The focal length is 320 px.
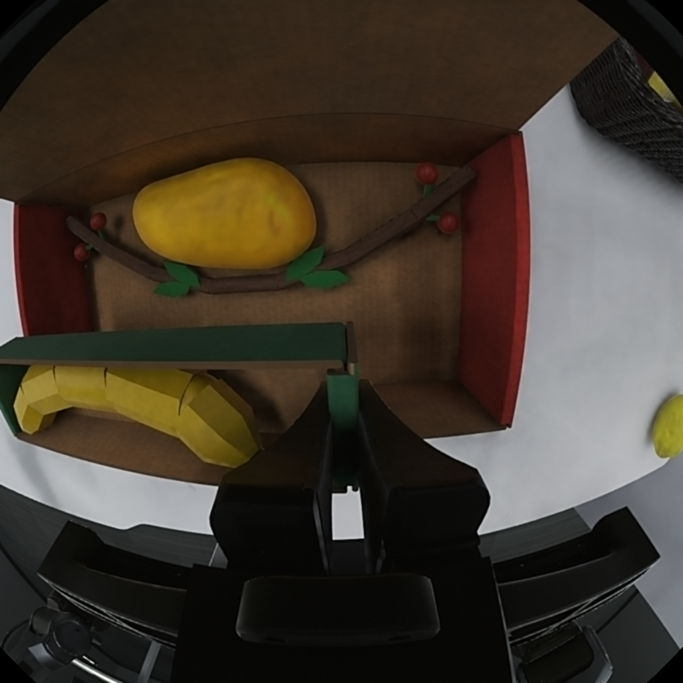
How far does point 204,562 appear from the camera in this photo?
4.267 feet

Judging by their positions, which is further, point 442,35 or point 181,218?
point 181,218

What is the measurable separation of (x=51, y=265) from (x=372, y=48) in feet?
0.808

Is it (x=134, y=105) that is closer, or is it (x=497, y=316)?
(x=134, y=105)

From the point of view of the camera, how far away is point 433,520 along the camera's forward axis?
2.01 inches

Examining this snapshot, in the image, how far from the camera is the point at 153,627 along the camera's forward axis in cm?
2.7

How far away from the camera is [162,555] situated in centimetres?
130.6

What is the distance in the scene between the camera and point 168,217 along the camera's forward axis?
5.54 inches

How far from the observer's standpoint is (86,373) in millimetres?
96

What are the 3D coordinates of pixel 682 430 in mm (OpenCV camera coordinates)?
(392, 102, 198)

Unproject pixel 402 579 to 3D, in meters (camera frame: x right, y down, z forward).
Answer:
(0.006, 0.023, 0.024)

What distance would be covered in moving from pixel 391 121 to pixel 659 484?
2.080ft

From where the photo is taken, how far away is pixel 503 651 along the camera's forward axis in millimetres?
18

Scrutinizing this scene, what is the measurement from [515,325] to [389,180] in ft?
0.408

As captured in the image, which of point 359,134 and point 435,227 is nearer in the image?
point 359,134

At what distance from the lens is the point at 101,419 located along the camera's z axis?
136mm

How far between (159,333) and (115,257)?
13.1 centimetres
